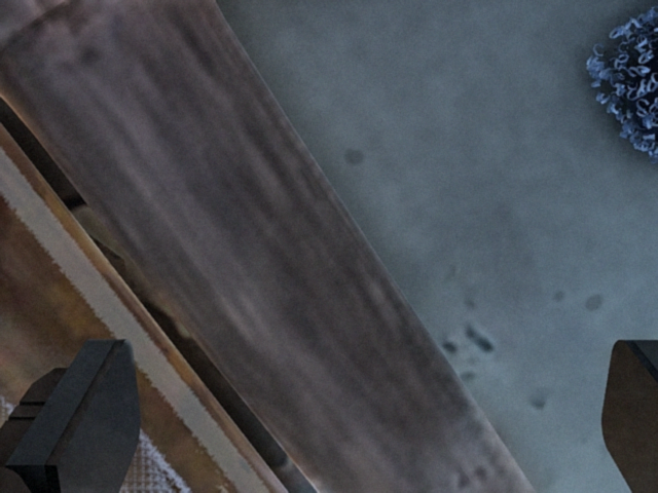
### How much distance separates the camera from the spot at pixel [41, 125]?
23.0 centimetres

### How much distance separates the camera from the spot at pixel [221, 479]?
28.7 centimetres

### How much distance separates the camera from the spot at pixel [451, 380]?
28.4 centimetres

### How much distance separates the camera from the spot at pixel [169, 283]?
24.7 centimetres

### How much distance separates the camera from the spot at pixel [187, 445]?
27.9 centimetres

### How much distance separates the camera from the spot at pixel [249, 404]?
27.3 centimetres

